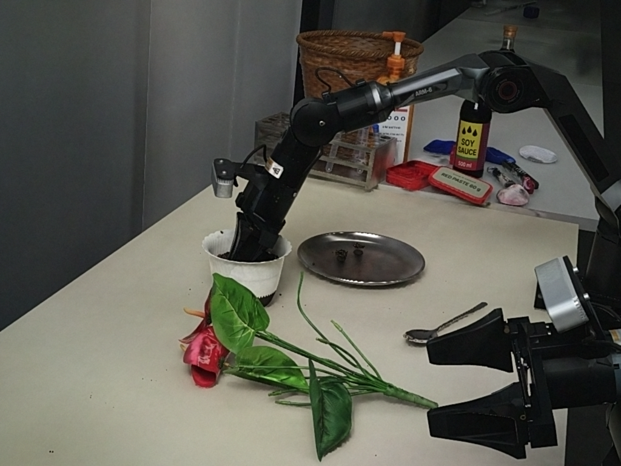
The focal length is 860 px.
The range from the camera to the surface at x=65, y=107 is 1.68 m.
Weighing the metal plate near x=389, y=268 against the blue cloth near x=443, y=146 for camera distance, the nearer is the metal plate.
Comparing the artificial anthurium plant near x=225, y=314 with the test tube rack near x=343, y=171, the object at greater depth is the test tube rack.
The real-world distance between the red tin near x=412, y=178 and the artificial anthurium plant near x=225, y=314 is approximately 0.78 m.
